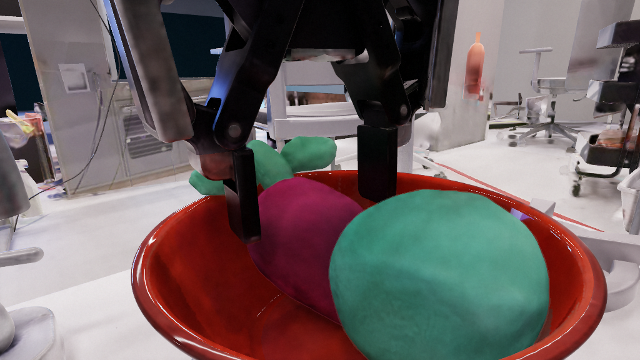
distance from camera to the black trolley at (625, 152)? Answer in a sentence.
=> It's roughly 1513 millimetres from the lens.
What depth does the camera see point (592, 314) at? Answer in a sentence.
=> It's roughly 83 millimetres from the lens.
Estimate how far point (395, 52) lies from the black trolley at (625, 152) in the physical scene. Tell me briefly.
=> Straight line: 1885 millimetres.
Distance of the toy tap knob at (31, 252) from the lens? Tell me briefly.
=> 159 millimetres, roughly.
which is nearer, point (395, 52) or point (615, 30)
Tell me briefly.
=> Should be point (395, 52).
